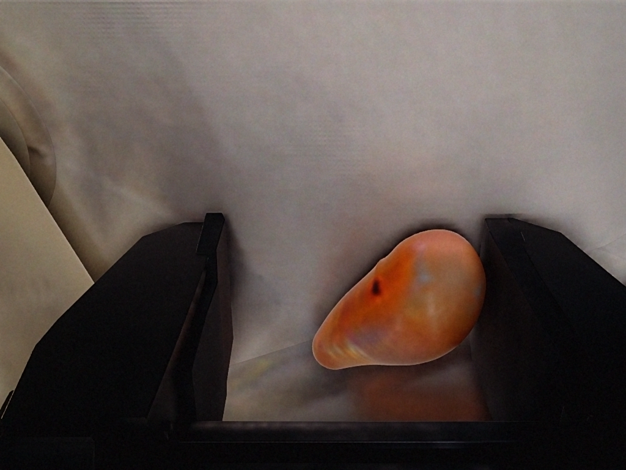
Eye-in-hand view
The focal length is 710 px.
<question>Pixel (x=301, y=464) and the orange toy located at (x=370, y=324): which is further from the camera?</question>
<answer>The orange toy located at (x=370, y=324), I'd say.</answer>
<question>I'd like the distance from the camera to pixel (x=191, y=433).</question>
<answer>Depth: 0.083 m.</answer>
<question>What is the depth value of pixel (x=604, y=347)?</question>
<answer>It's roughly 0.083 m from the lens.</answer>
